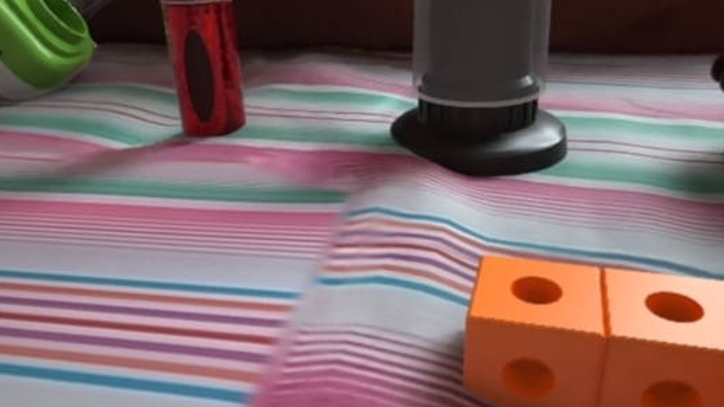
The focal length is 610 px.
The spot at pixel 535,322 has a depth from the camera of nine centimetres.
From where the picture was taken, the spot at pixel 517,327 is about nine centimetres away.
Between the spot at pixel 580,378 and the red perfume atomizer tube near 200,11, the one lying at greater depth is the red perfume atomizer tube near 200,11.
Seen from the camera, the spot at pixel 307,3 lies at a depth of thirty-two centimetres.
